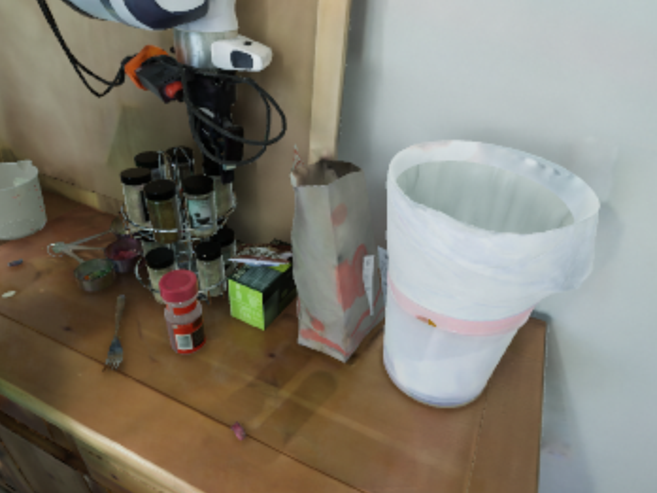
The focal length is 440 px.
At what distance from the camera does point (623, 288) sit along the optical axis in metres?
0.726

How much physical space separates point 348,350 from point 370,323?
80 mm

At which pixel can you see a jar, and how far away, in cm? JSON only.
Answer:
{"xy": [167, 220], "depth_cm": 65.4}

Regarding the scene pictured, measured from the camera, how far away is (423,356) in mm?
578

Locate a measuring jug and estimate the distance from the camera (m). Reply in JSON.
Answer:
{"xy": [10, 203], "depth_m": 0.848}

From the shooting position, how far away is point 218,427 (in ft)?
1.958

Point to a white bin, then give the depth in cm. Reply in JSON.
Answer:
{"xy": [444, 323], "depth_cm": 52.5}

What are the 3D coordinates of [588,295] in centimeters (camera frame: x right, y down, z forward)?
(45.8, 8.5, 76.1)

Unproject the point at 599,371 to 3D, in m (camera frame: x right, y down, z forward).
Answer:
(0.518, 0.236, 0.830)

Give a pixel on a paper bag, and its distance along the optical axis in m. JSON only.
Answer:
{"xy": [331, 316], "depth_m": 0.652}

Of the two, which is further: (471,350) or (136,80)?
(136,80)

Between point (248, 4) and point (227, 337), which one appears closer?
point (248, 4)

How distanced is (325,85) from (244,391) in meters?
0.459

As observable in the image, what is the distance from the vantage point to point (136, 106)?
81.6 cm

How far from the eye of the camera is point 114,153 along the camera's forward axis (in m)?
0.902

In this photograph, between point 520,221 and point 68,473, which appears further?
point 68,473

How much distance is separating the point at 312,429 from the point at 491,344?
26.2cm

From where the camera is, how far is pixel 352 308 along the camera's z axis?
65.2 cm

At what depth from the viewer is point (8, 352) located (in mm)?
681

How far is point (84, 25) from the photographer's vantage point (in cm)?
78.1

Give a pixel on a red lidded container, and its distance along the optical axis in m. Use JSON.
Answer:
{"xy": [184, 316], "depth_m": 0.649}

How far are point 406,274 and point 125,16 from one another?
0.437m
